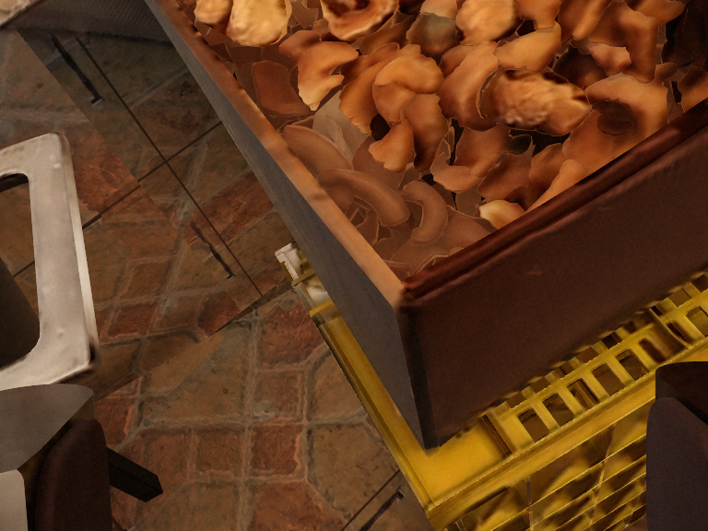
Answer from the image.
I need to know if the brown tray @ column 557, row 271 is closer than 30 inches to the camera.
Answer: Yes.
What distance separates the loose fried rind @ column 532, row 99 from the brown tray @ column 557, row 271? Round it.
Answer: 4 inches.
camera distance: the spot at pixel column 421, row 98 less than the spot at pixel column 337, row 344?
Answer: Yes.
